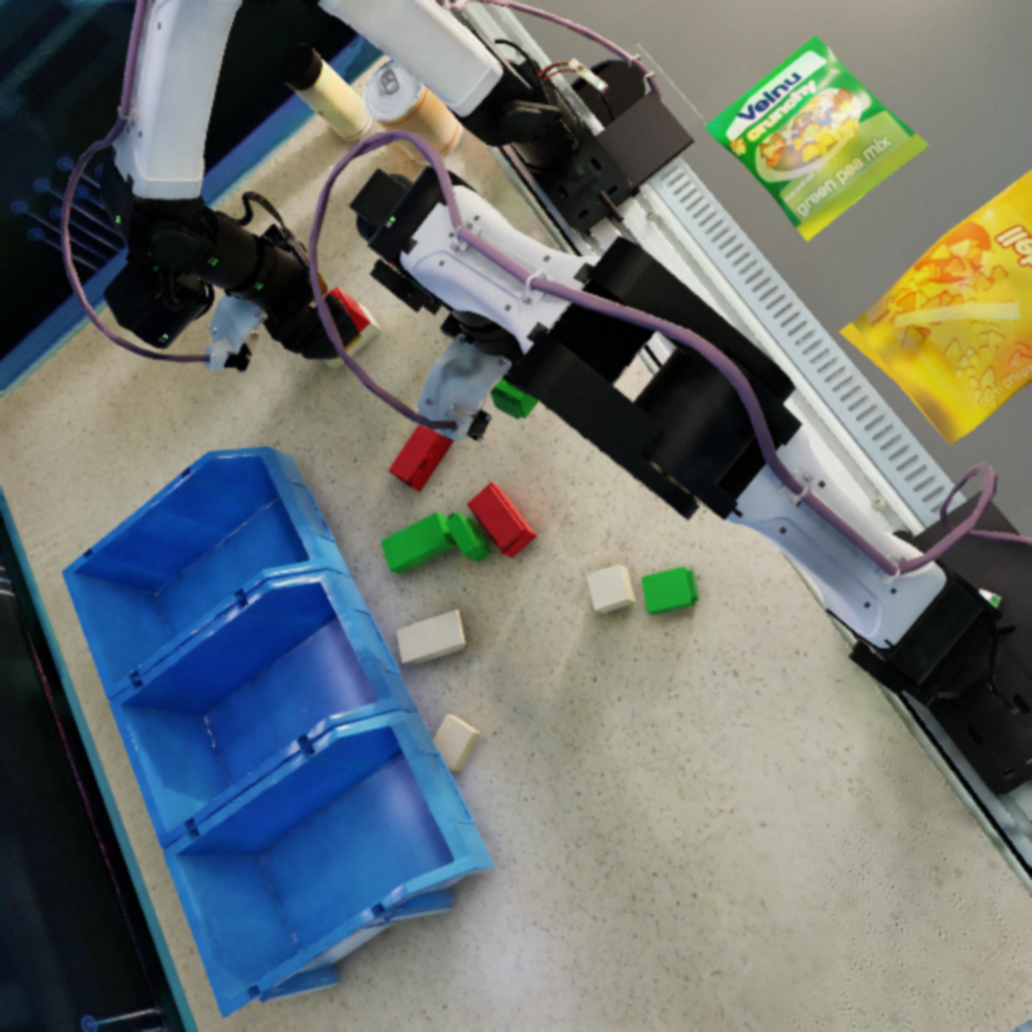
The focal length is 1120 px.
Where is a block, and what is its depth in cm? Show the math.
Pixel: (418, 645)
Edges: (425, 620), (437, 657)
Apparent size = sqrt((437 - 425)^2 + (657 - 620)^2) = 39 px
Actual size ≈ 3.5 cm
Depth = focal length * actual size / apparent size = 1120 * 3.5 / 39 = 100.5 cm
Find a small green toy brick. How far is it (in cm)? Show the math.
Pixel: (463, 531)
Edges: (454, 512), (481, 560)
Apparent size = sqrt((481 - 454)^2 + (560 - 512)^2) = 55 px
Actual size ≈ 5.2 cm
Depth = focal length * actual size / apparent size = 1120 * 5.2 / 55 = 105.9 cm
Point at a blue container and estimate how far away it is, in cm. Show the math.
Pixel: (326, 640)
Edges: (130, 761), (378, 627)
Apparent size = sqrt((378 - 130)^2 + (761 - 627)^2) = 282 px
Actual size ≈ 25.2 cm
Depth = focal length * actual size / apparent size = 1120 * 25.2 / 282 = 100.1 cm
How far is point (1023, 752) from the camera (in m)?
0.80
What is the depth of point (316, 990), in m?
1.01
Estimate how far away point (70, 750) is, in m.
1.21
